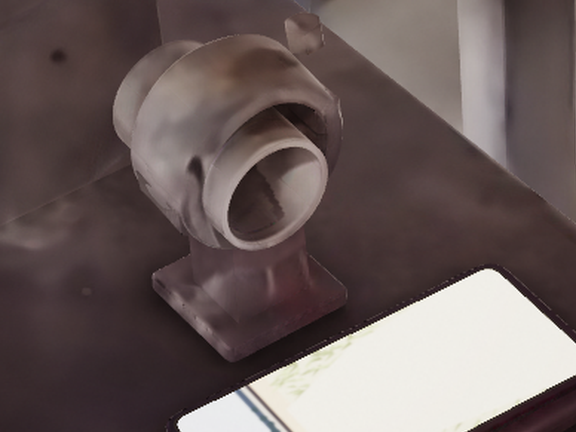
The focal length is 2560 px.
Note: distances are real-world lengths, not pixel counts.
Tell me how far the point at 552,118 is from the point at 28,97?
46.6 cm

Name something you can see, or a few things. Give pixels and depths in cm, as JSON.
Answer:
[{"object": "short pipe", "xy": [245, 199], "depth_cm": 101.0}, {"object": "mobile phone", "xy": [337, 423], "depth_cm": 98.5}, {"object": "grey metal pipe fitting", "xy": [221, 272], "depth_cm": 101.9}]

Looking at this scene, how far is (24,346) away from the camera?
3.380 feet

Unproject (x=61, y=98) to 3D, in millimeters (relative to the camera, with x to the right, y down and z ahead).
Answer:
(-94, -49, 1065)

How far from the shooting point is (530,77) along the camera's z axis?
1.42m

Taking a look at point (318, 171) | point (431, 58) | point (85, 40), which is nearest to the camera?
point (318, 171)

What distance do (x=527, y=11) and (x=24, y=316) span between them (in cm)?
44.6

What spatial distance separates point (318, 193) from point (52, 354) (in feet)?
0.42

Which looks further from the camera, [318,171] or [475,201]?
[475,201]

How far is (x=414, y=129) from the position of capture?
1132 mm

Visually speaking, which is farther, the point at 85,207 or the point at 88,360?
the point at 85,207

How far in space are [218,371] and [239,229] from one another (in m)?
0.06

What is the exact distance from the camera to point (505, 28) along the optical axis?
1.39 m

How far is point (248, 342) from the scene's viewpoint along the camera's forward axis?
1.02 meters

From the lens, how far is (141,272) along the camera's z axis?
3.487ft

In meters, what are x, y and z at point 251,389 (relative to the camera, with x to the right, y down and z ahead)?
(-0.014, 0.068, 0.998)

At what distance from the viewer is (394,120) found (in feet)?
3.73

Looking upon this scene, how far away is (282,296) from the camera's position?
1.04m
